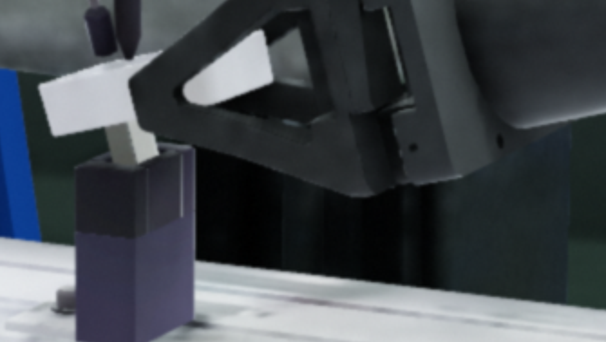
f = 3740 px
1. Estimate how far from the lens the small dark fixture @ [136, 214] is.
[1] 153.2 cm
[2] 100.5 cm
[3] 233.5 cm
2
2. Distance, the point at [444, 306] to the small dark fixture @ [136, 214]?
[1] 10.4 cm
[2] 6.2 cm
1
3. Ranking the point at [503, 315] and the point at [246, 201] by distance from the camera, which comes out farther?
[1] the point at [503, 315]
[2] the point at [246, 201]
2
